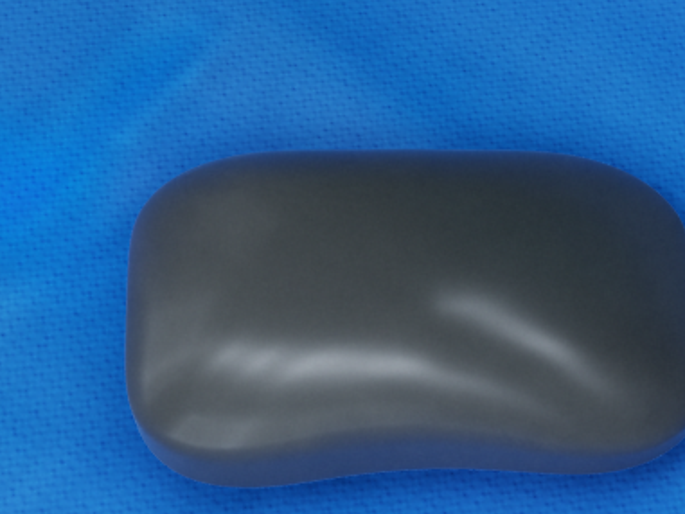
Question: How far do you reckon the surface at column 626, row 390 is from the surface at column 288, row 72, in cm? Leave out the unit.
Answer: 10.8

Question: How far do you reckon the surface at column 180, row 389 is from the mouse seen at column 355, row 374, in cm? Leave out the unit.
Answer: 3.0

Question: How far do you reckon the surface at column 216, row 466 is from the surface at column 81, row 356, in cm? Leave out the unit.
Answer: 4.6

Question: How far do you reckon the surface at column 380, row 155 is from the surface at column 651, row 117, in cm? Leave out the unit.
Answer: 6.9

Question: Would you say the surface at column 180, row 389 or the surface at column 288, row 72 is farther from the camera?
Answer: surface at column 288, row 72

